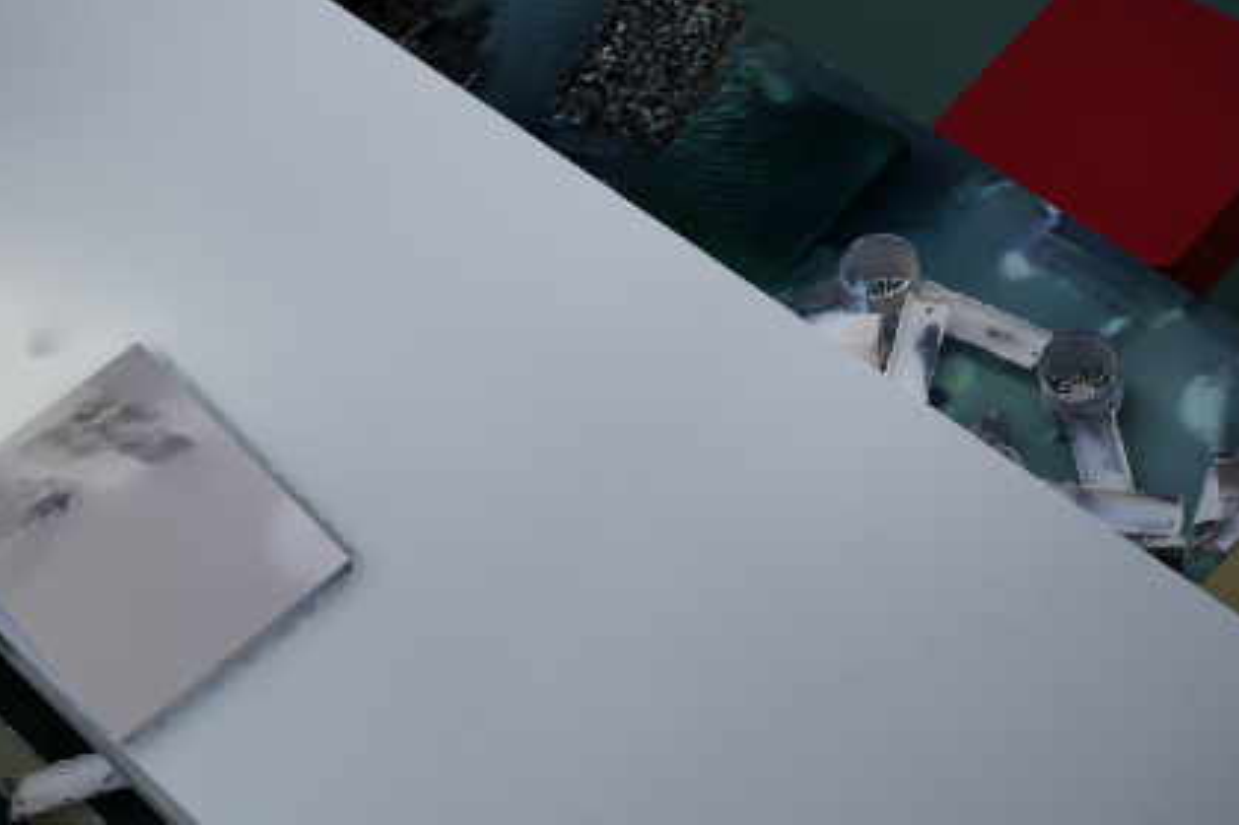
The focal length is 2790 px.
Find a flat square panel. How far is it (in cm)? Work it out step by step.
Pixel: (75, 551)
Edge pixels: (23, 630), (241, 448)
Size in pixels = sqrt((241 - 23)^2 + (630 - 448)^2) = 284 px
Real size ≈ 14.8 cm
Depth = focal length * real size / size in pixels = 2790 * 14.8 / 284 = 145.4 cm
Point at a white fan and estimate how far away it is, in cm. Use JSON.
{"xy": [39, 799], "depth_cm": 191.4}
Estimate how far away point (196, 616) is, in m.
1.43
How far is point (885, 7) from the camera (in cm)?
325.5
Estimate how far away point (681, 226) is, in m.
2.11
